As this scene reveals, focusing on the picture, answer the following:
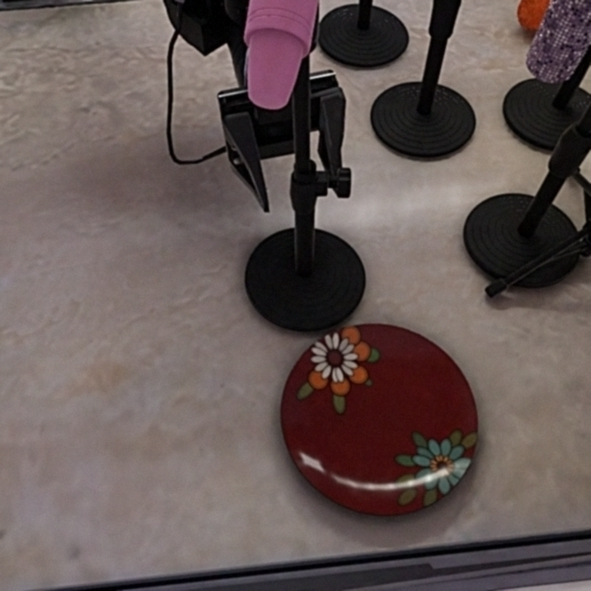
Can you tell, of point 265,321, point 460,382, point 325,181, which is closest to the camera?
point 325,181

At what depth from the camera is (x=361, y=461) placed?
0.460m

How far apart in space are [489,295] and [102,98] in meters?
0.493

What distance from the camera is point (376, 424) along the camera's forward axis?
475 mm

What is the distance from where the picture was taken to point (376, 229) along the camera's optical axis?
576mm

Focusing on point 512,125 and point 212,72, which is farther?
point 212,72

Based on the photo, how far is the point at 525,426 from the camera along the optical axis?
0.477 meters

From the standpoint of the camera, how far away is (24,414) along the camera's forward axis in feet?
1.607

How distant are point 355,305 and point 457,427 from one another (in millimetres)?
140

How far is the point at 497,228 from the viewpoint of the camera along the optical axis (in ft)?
1.824

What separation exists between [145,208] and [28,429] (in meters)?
0.242

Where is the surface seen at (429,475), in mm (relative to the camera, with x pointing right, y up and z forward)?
(105, -142, 448)

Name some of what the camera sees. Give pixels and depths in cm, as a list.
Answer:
- pink microphone [282,56]: 24.0 cm
- black tripod stand [565,248]: 50.9 cm
- dark red round plate [353,396]: 48.7 cm

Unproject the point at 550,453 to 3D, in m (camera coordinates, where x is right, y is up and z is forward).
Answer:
(0.209, -0.130, 0.466)

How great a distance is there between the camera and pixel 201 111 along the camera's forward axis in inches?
26.01

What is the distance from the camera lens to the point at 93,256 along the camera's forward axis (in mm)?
567

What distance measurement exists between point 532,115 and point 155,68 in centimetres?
44.6

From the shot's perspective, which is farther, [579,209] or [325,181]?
[579,209]
